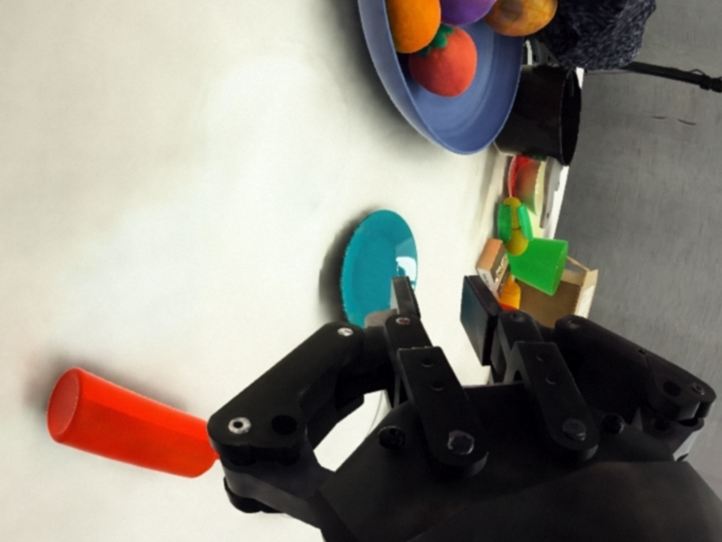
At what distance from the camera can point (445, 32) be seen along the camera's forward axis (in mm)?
243

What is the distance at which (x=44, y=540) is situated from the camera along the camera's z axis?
14.9 cm

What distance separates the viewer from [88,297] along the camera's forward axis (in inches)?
6.24

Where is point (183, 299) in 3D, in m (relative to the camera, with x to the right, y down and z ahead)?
(-0.091, 0.015, 0.199)

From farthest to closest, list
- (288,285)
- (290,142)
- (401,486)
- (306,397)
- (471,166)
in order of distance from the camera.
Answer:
(471,166) → (288,285) → (290,142) → (306,397) → (401,486)

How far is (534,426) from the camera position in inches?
3.33

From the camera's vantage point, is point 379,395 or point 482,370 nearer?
point 379,395

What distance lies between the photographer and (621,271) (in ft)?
2.959

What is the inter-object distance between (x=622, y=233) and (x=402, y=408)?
1.061 meters

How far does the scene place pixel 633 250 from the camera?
89.6 cm

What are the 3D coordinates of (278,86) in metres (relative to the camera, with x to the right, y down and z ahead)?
(-0.045, -0.100, 0.209)

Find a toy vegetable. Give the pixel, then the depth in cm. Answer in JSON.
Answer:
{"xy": [513, 231], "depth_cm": 48.7}

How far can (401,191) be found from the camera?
32.6cm

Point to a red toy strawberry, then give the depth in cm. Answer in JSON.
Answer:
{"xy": [448, 78], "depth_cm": 25.6}

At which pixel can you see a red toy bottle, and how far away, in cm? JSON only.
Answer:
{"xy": [108, 433], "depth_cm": 14.3}

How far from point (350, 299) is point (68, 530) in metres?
0.238

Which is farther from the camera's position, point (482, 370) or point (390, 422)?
point (482, 370)

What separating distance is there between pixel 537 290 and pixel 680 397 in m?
0.562

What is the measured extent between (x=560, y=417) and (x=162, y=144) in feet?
0.602

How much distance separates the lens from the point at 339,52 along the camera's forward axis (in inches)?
9.26
